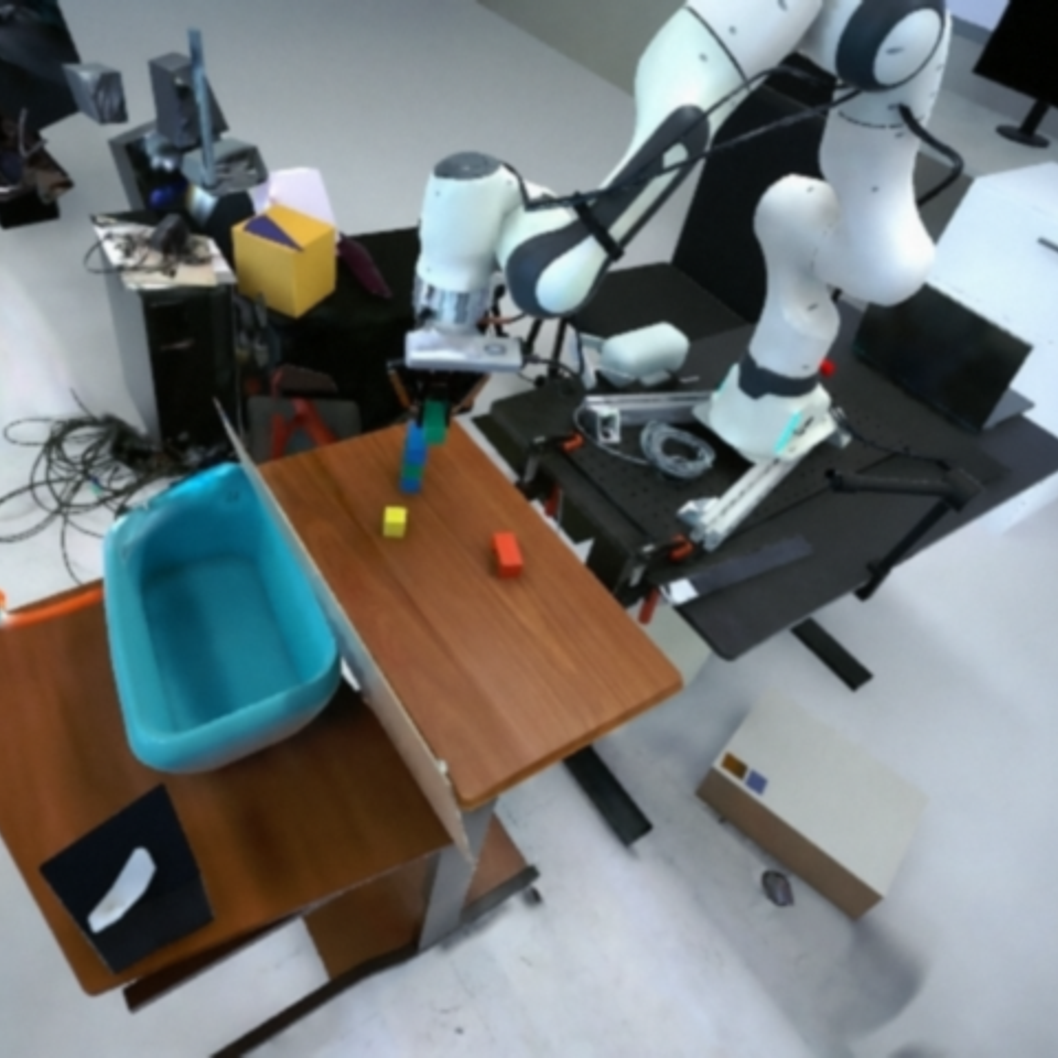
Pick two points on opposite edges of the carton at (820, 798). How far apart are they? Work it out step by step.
Real size ≈ 30.3 cm
Opposite edges: (778, 859), (858, 747)
Apparent size = √((858 − 778)² + (859 − 747)²) = 138 px
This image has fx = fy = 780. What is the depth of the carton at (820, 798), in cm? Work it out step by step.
Depth = focal length × real size / apparent size = 780 × 30.3 / 138 = 171.3 cm
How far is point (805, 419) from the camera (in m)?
1.28
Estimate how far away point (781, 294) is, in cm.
113.2
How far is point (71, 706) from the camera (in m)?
1.01
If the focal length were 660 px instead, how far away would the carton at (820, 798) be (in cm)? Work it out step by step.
Depth = focal length × real size / apparent size = 660 × 30.3 / 138 = 144.9 cm
